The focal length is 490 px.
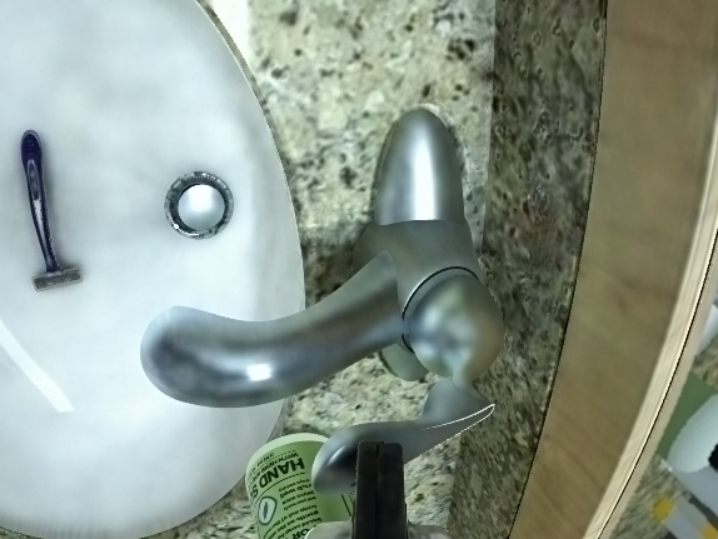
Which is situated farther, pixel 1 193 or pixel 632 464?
pixel 1 193

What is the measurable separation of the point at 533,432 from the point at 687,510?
0.338 ft

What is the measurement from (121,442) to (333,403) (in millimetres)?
221

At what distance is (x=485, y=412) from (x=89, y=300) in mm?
336

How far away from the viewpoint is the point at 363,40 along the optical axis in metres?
0.210

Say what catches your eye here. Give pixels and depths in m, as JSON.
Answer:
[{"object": "tap", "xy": [293, 353], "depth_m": 0.176}, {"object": "faucet", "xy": [470, 339], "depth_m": 0.187}, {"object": "sink drain", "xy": [210, 208], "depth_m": 0.370}, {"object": "razor", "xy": [53, 270], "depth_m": 0.326}]

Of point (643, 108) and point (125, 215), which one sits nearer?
point (643, 108)

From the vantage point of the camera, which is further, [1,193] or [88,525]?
[88,525]

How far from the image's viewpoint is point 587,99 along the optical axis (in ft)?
0.582

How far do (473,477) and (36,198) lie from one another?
1.250 feet

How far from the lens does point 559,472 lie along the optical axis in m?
0.233

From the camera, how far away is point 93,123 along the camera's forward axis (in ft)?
1.027

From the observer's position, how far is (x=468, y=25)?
0.727 feet

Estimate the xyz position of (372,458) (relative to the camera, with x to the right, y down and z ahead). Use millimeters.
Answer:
(3, 50, 122)

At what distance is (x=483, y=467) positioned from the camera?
0.319 m

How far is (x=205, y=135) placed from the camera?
1.147 ft

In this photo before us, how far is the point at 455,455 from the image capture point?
359 mm

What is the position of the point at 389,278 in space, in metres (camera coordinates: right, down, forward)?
(0.013, 0.004, 0.212)
